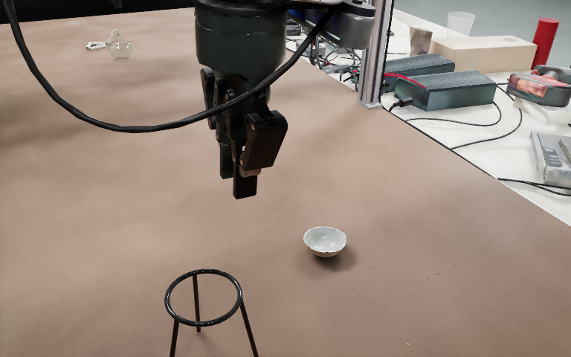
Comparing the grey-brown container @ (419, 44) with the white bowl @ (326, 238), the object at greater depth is the grey-brown container.
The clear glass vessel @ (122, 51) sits 149.4 centimetres from the camera.
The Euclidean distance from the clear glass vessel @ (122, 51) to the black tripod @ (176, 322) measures 118.9 centimetres.
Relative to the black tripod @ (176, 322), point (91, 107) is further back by 73.6 centimetres.
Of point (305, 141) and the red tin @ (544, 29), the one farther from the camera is the red tin @ (544, 29).
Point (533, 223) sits 86.6 centimetres from the camera.
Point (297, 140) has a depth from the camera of 110.9 centimetres.
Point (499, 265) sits 76.9 centimetres from the camera.
